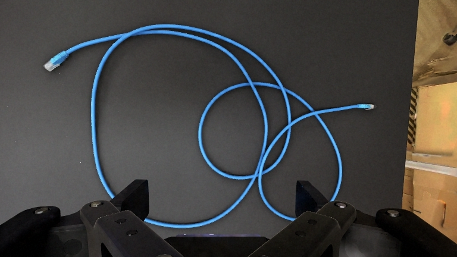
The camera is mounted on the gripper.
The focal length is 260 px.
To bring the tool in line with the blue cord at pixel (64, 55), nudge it left.
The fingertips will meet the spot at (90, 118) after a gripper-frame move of 23 centimeters to the left, 3 centimeters up and 28 centimeters forward.
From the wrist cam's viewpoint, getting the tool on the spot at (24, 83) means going up.
